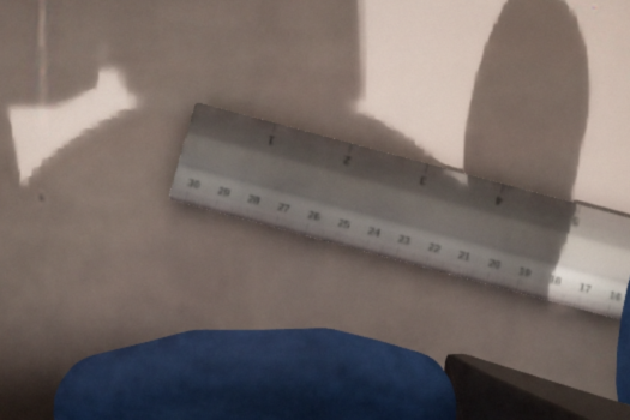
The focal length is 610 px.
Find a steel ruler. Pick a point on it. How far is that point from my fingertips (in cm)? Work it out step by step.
Where the fingertips would meet: at (206, 397), depth: about 8.5 cm
Steel ruler: at (303, 185), depth: about 19.7 cm
Ahead = object depth - fingertip depth = 19.7 - 8.5 = 11.2 cm
Right of the fingertips: about 1.7 cm
Down from the fingertips: about -3.3 cm
Total distance = sqrt(ahead^2 + right^2 + down^2) = sqrt(11.2^2 + 1.7^2 + (-3.3)^2) = 11.8 cm
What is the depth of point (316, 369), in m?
0.06
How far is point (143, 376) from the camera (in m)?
0.06
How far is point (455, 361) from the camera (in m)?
0.08
